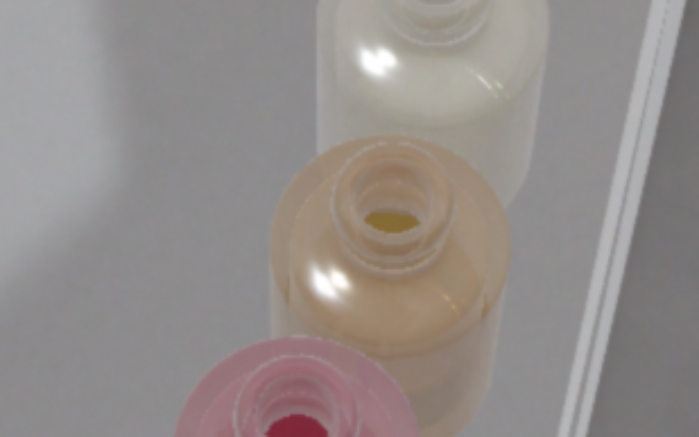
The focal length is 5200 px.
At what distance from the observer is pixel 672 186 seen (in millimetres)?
583

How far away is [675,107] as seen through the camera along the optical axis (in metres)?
0.59

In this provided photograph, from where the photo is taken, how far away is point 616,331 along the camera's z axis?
1.892 feet

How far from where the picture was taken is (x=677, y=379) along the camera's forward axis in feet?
1.89
